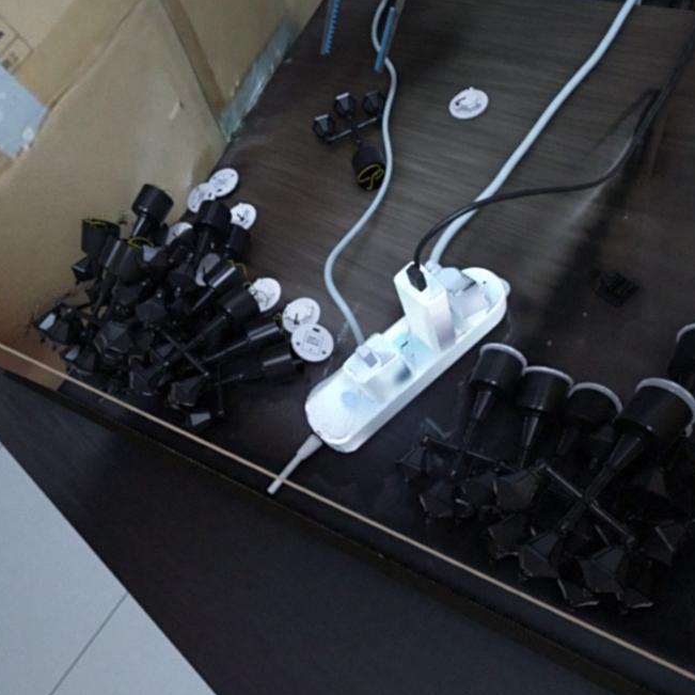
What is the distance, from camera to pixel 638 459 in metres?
0.327

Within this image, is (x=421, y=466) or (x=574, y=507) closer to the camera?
(x=574, y=507)

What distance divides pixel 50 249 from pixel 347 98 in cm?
35.0

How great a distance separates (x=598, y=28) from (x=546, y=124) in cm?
13.2

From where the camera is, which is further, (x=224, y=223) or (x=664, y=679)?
(x=224, y=223)

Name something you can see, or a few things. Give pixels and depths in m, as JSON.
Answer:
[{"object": "white power strip", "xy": [353, 413], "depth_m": 0.405}, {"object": "black lamp", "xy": [369, 160], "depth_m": 0.519}]

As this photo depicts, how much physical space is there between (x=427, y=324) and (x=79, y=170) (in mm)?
361

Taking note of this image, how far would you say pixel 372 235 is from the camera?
0.519m

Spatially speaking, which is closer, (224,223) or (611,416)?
(611,416)

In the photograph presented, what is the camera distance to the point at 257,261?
0.552m

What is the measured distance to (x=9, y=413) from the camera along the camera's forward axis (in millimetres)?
566

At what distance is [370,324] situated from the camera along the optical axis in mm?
472

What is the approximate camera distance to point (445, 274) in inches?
15.96

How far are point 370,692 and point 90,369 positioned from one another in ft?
1.206

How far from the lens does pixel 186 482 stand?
45.6 centimetres

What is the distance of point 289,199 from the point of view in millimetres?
579

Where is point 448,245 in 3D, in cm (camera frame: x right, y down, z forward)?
(9.5, -9.4, 48.5)

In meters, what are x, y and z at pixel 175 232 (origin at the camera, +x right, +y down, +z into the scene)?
(-0.193, -0.126, 0.582)
